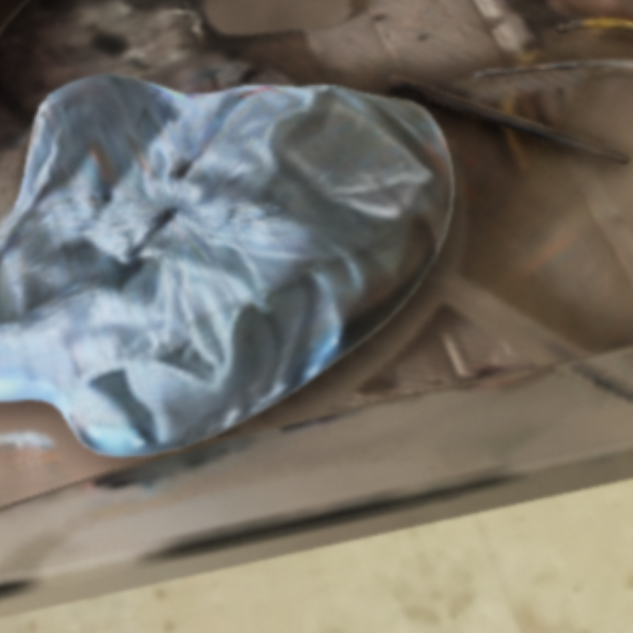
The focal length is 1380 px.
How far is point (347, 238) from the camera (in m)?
0.492
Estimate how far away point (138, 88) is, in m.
0.519
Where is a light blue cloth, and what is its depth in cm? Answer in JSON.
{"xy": [205, 205], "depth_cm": 50.4}
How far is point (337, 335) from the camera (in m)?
0.478
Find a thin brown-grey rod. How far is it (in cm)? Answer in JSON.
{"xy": [479, 112], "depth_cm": 55.7}
